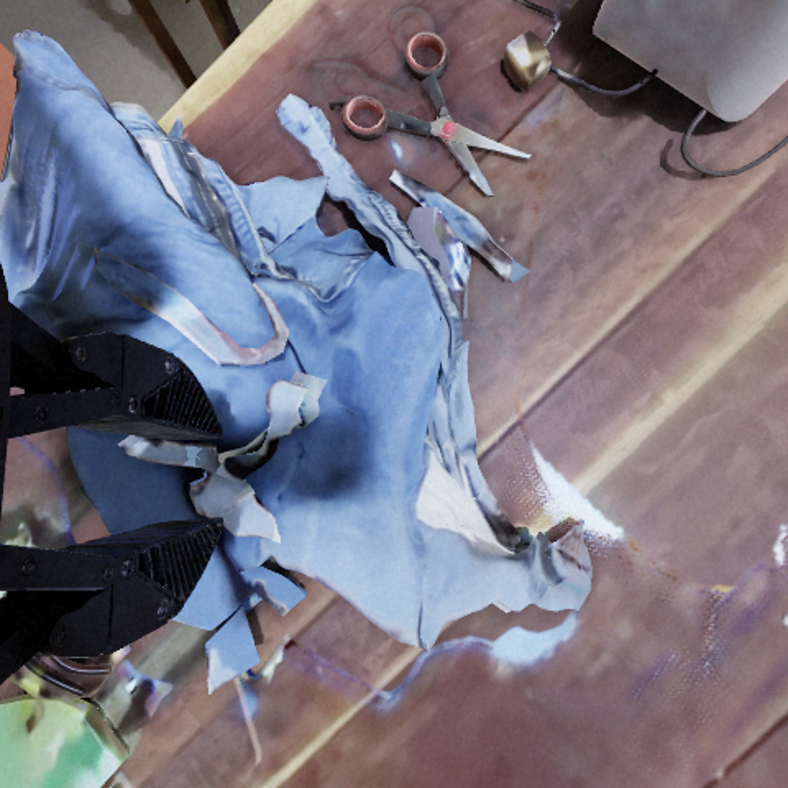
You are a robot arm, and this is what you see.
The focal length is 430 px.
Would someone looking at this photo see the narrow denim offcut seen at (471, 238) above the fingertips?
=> yes
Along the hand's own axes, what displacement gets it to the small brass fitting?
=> right: 0.173 m, up: 0.281 m, forward: 0.078 m
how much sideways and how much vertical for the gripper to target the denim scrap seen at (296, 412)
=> right: 0.032 m, up: 0.035 m
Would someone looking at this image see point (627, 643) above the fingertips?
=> no
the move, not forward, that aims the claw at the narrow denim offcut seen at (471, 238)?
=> right: 0.141 m, up: 0.159 m
